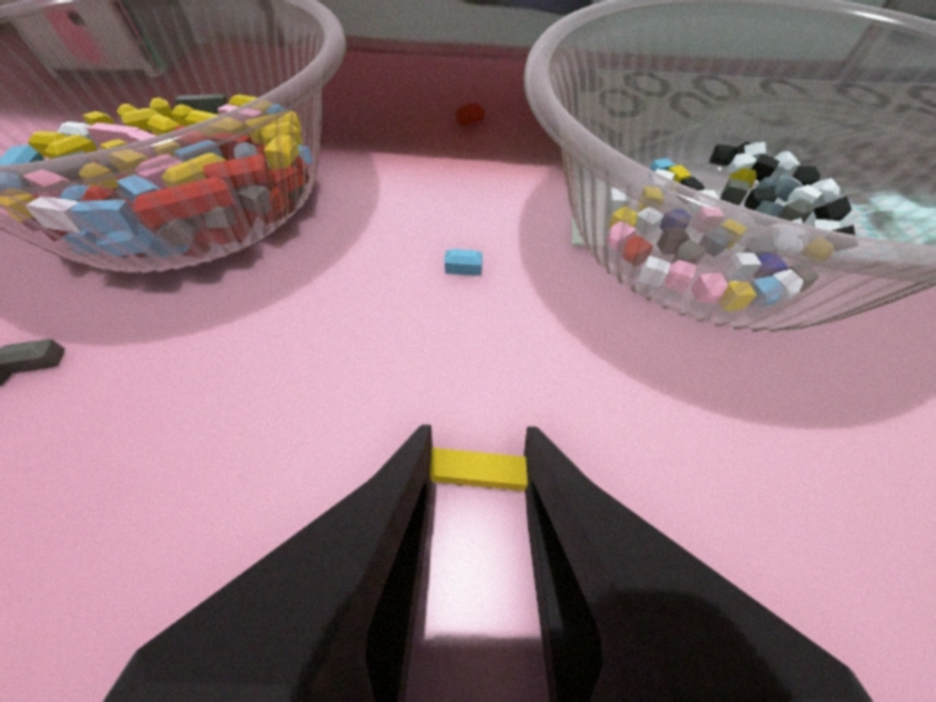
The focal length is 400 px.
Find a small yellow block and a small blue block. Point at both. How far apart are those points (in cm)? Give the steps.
Small yellow block: pixel (486, 470), depth ≈ 10.8 cm
Small blue block: pixel (461, 266), depth ≈ 15.6 cm
Difference in the image plane ≈ 6.6 cm
Depth difference = 15.6 − 10.8 = 4.8 cm
Total distance = √(difference in the image plane² + depth difference²) = √(6.6² + 4.8²) = 8.2 cm
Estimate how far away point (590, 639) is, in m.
0.081
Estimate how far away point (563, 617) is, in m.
0.083
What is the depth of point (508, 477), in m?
0.107
